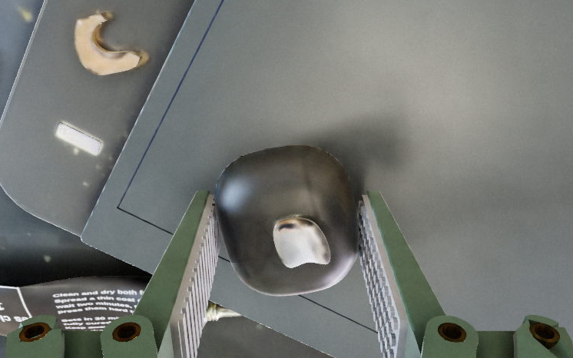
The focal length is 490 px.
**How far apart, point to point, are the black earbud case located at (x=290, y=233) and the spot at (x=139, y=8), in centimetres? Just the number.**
10.7

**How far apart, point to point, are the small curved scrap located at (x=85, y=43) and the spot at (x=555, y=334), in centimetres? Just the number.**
18.5

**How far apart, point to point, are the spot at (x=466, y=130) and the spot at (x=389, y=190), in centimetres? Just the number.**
3.7

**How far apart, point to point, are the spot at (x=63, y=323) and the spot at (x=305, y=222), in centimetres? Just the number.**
17.0

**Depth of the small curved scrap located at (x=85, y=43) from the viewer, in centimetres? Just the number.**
19.3

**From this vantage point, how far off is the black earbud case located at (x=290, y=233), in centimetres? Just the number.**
16.0

